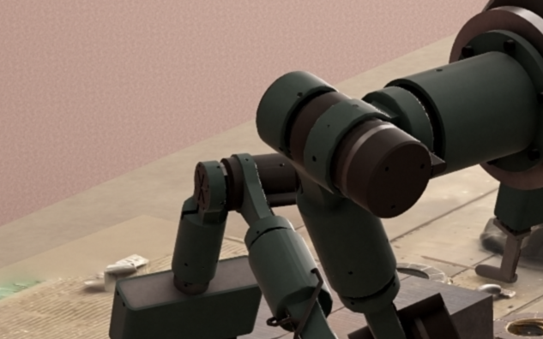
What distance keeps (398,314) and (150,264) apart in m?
1.083

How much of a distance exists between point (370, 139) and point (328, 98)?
0.239 feet

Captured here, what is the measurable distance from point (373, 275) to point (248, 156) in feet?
1.148

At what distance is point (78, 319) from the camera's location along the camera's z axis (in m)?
4.303

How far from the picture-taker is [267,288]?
3513mm

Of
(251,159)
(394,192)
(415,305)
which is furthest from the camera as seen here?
(251,159)

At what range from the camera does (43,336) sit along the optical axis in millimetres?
4253

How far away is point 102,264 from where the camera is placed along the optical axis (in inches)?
176.63

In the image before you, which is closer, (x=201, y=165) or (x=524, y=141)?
(x=524, y=141)

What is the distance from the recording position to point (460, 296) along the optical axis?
4052 mm

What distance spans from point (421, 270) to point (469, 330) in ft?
1.130

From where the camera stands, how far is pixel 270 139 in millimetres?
3196

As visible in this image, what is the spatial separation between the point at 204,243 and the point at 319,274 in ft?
0.653

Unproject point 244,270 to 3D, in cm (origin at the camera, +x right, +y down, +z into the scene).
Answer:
(-2.8, 10.4, 374.9)

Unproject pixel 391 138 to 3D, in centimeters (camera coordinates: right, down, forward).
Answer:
(10.2, -2.7, 311.3)

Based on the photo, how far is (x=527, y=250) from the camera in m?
4.441

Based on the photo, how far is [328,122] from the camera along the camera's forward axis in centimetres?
313.9

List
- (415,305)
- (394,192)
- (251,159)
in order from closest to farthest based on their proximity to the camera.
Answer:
(394,192)
(415,305)
(251,159)

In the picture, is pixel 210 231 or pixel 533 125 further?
pixel 210 231

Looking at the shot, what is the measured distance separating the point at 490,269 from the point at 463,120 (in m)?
1.195

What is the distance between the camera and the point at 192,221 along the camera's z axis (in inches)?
143.42

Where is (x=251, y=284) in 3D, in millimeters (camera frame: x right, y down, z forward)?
(-20, 118, 3736)

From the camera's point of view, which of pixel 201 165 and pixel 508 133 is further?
pixel 201 165
